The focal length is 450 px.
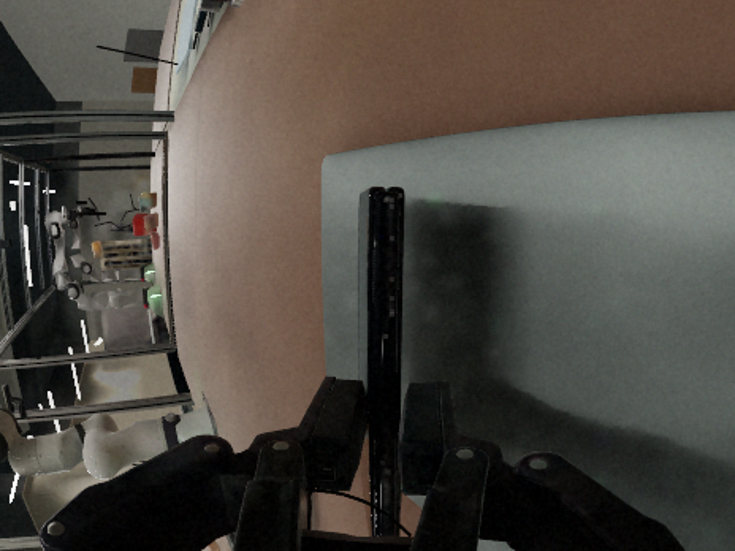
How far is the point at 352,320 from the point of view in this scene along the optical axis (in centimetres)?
29.2

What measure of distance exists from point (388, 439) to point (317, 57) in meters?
0.321

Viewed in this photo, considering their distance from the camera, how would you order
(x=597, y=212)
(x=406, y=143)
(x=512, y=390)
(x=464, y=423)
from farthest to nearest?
(x=406, y=143) → (x=464, y=423) → (x=512, y=390) → (x=597, y=212)

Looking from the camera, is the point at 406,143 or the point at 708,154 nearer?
the point at 708,154

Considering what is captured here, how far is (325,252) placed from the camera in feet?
1.054

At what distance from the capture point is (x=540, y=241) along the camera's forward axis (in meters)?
0.152

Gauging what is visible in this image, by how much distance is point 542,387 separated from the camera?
15.7cm

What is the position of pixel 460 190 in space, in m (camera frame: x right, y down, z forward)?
(0.040, -0.037, 0.188)

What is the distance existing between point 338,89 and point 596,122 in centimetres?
23.7

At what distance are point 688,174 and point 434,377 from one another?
153mm

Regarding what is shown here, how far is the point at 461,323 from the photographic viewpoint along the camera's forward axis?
19.6 centimetres

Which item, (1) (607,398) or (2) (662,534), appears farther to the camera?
(1) (607,398)

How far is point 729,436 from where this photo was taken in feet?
0.304

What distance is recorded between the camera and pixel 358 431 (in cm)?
13.5

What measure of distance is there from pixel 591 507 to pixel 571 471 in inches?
0.60

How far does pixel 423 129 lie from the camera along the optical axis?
0.234 m

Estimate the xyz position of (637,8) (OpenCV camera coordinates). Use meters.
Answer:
(0.093, -0.095, 0.117)

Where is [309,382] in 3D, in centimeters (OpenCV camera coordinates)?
(-5.7, 10.3, 42.1)

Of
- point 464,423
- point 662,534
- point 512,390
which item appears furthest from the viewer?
point 464,423

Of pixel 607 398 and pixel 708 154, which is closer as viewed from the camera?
pixel 708 154

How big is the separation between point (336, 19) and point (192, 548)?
0.355 metres

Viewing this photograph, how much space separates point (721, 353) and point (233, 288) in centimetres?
67.0

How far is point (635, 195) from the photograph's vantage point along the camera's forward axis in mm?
116
